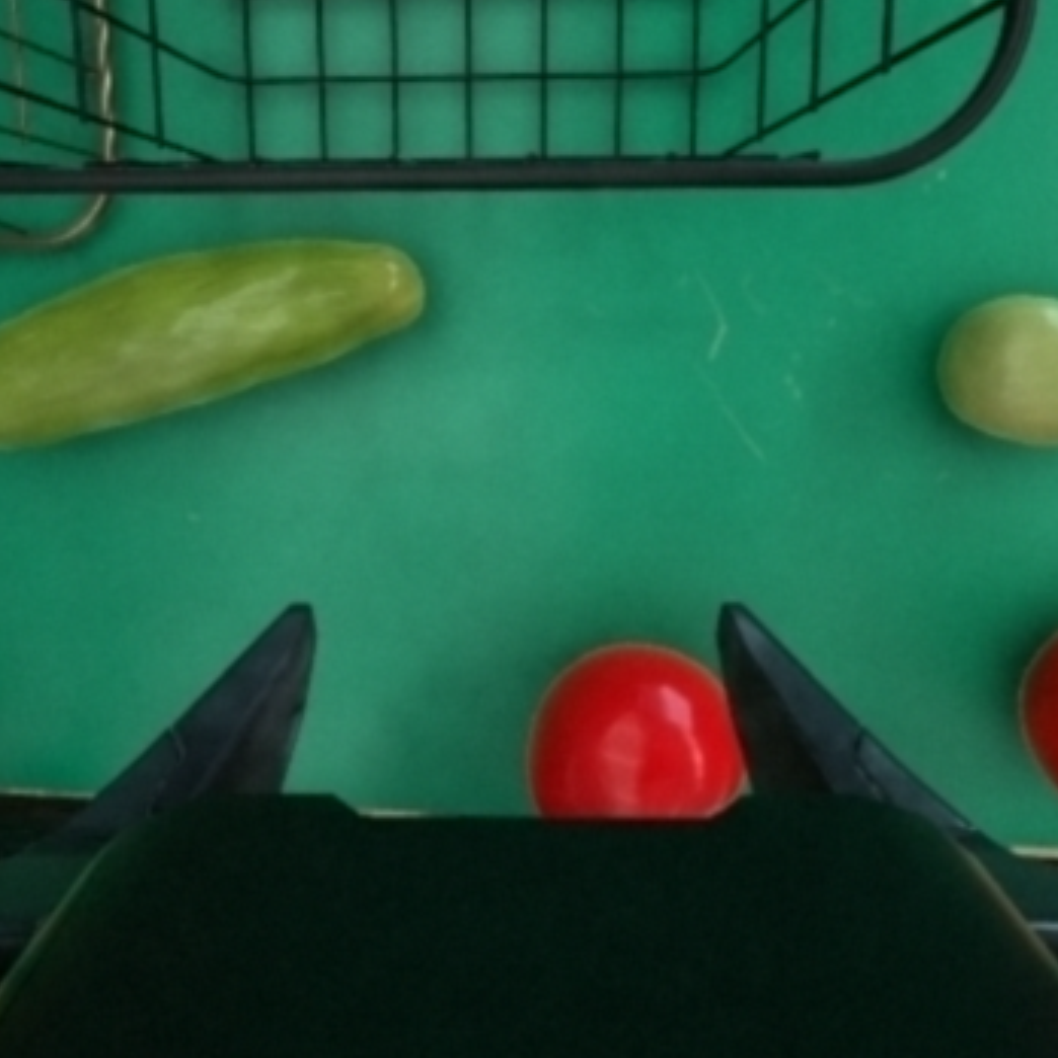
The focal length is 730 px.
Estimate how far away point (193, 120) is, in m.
0.254
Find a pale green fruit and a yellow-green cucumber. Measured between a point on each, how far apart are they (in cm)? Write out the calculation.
Pale green fruit: at (1041, 393), depth ≈ 21.1 cm
Yellow-green cucumber: at (199, 348), depth ≈ 21.6 cm
Gap in the image plane ≈ 24.6 cm
Depth gap = 21.6 − 21.1 = 0.5 cm
Distance = √(gap in the image plane² + depth gap²) = √(24.6² + 0.5²) = 24.6 cm
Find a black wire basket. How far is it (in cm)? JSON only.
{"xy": [211, 180], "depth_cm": 13.4}
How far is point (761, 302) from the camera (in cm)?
25.2
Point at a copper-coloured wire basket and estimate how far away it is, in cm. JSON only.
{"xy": [7, 241], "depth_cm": 25.7}
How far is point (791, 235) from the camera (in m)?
0.249
